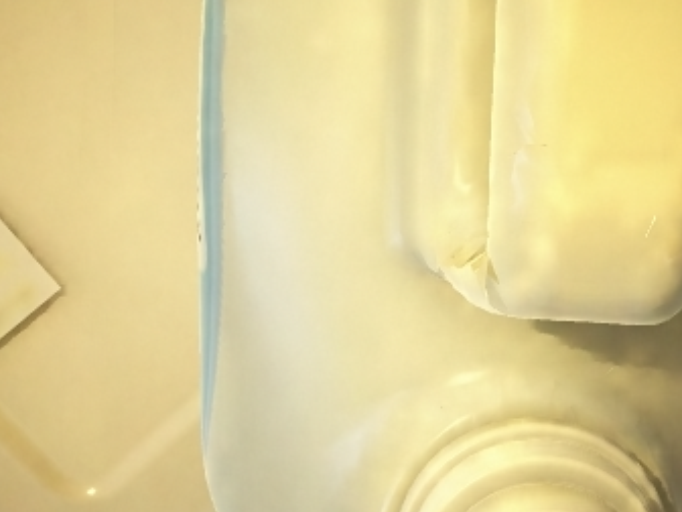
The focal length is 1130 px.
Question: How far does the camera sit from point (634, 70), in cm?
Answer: 16.0 cm.

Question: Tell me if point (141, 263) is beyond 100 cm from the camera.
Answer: No.

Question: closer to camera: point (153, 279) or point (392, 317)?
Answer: Point (392, 317).

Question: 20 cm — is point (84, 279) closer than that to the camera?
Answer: No.

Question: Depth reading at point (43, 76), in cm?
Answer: 42.4 cm.

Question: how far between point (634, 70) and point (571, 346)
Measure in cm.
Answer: 8.1 cm.

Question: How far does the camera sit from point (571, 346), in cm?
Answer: 22.8 cm.

